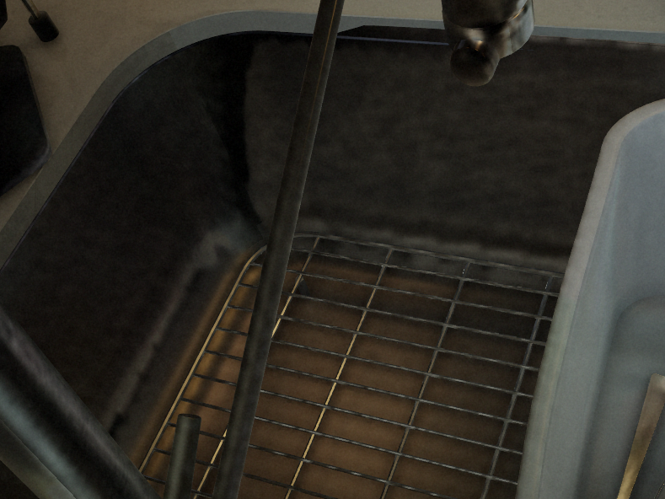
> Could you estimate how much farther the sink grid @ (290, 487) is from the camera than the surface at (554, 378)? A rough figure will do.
The extra depth of the sink grid @ (290, 487) over the surface at (554, 378) is 22 cm.
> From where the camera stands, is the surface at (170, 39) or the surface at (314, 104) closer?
Between the surface at (170, 39) and the surface at (314, 104), the one more in the foreground is the surface at (314, 104).
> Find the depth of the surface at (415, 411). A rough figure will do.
The surface at (415, 411) lies at roughly 77 cm from the camera.
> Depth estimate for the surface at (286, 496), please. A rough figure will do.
Seen from the camera, the surface at (286, 496) lies at a depth of 75 cm.
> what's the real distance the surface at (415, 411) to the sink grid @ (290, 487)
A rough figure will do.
Straight-line distance, the surface at (415, 411) to the sink grid @ (290, 487): 11 cm.
